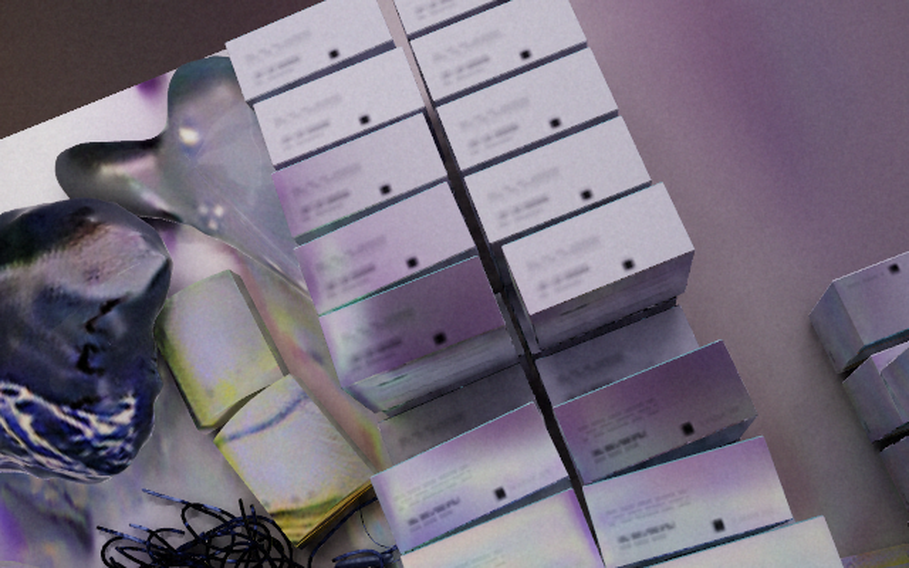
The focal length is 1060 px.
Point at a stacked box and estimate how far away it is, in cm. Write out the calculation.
Position in the image: (374, 247)
Edge pixels: (304, 279), (463, 218)
Apparent span = sqrt((463 - 304)**2 + (279 - 218)**2) = 170 px
Actual span ~ 10.1 cm
Depth = focal length * actual span / apparent span = 1060 * 10.1 / 170 = 63.0 cm
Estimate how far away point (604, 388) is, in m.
0.589
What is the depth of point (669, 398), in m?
0.582
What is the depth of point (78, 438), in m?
0.742
